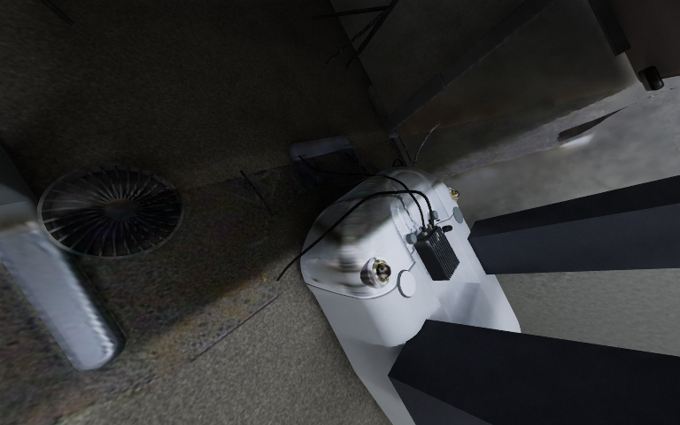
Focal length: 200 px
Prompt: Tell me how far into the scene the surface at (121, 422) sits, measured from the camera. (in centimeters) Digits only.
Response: 38.0

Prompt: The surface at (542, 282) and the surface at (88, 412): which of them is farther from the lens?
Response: surface at (542, 282)

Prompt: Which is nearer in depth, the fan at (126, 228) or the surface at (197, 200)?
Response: fan at (126, 228)

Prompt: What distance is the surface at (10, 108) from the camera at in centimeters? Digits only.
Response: 41.0

